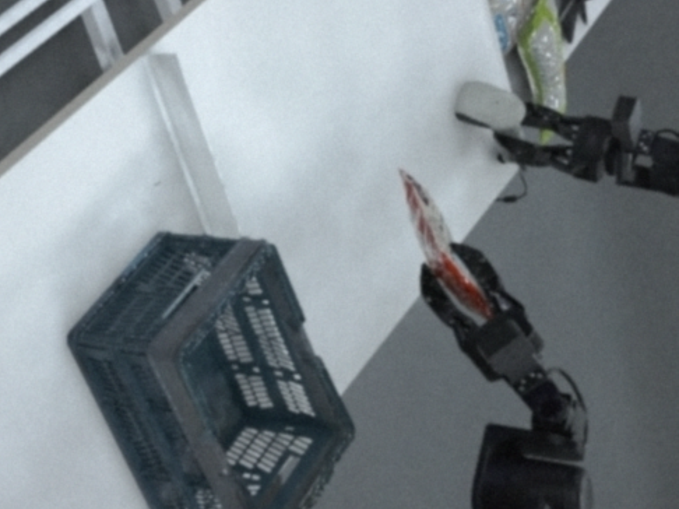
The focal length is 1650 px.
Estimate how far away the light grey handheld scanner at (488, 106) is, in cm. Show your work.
True size ≈ 10.1 cm
Opposite edges: (456, 97), (523, 116)
Size in pixels = √((523 - 456)² + (116 - 97)²) = 70 px
Distance from the camera = focal length · true size / size in pixels = 1650 · 10.1 / 70 = 238.1 cm
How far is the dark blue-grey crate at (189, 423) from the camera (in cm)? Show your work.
True size ≈ 24.9 cm
Opposite edges: (116, 442), (311, 344)
Size in pixels = √((311 - 116)² + (442 - 344)²) = 218 px
Distance from the camera = focal length · true size / size in pixels = 1650 · 24.9 / 218 = 188.5 cm
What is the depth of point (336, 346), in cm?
223.1
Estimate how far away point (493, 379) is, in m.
1.95
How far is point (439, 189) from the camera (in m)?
2.42
